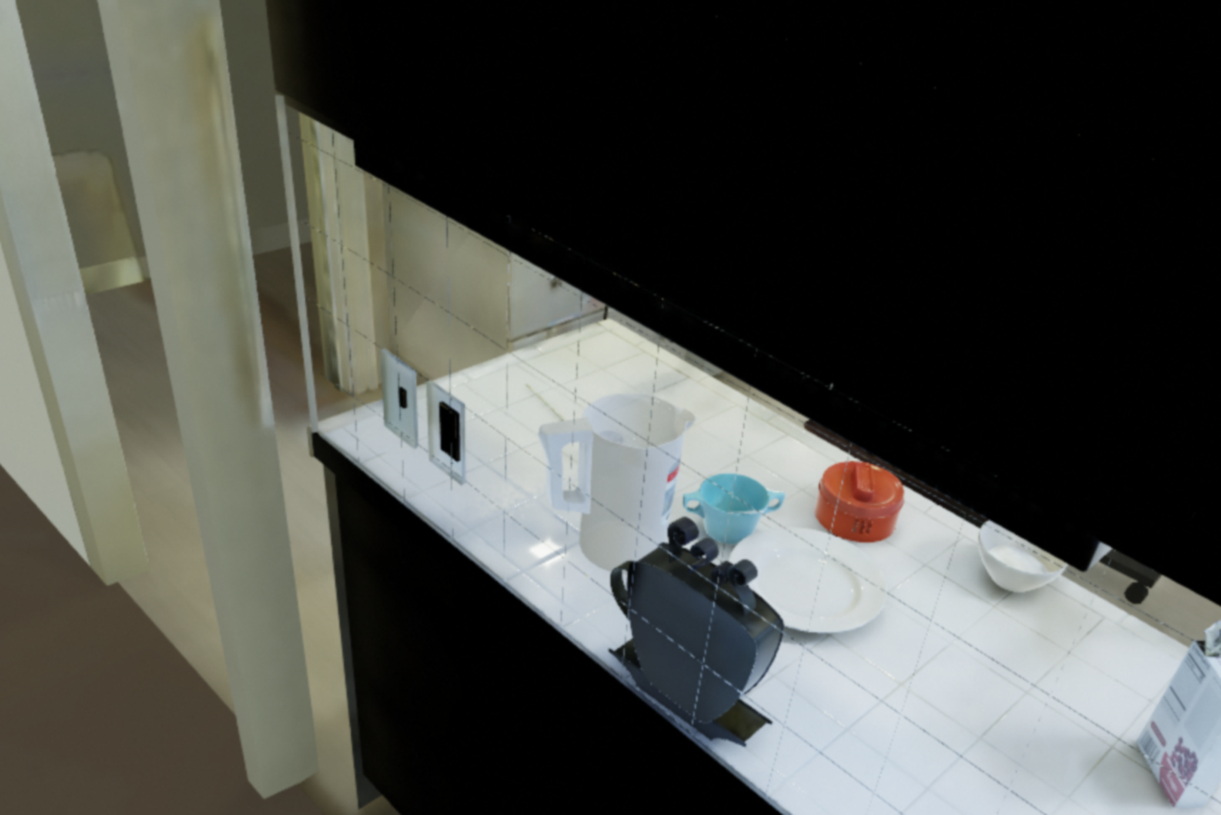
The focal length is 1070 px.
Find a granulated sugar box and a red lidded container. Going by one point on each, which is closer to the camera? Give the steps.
Granulated sugar box: at (1206, 681), depth: about 114.7 cm
Red lidded container: at (883, 497), depth: about 152.4 cm
Compare the depths: 114.7 < 152.4
Closer to the camera: granulated sugar box
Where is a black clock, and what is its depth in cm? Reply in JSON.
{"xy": [731, 643], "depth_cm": 110.4}
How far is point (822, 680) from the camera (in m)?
1.30
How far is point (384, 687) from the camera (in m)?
1.88
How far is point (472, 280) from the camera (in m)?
2.98
